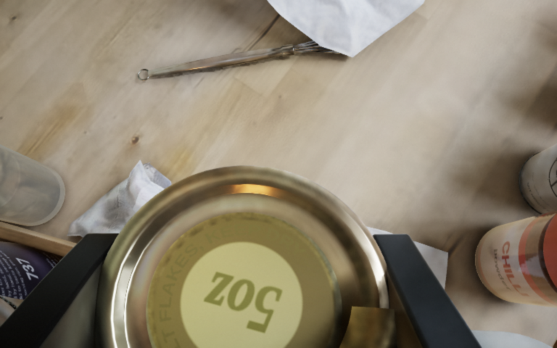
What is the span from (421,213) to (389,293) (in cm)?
26.5

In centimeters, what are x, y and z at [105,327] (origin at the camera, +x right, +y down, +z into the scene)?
(-2.7, 2.4, 7.1)

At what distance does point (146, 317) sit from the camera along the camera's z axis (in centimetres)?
7.3

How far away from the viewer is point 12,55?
366 millimetres

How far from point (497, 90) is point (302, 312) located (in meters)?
0.33

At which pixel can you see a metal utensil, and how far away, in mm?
(219, 63), 347 mm

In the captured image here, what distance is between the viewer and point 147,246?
0.249 ft

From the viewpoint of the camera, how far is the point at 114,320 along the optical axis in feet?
0.23

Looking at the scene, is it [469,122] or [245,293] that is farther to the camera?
[469,122]

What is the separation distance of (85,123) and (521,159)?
0.33m

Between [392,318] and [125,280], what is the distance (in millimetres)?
43

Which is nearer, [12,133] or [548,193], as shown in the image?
[548,193]

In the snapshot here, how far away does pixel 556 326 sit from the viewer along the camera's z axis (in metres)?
0.30

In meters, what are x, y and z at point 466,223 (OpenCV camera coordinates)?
(0.134, 0.035, 0.320)

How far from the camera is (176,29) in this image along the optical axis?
0.36 meters

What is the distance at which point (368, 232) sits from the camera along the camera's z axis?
75 mm

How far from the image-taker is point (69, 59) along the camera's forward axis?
1.191 ft

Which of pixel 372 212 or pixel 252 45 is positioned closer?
pixel 372 212
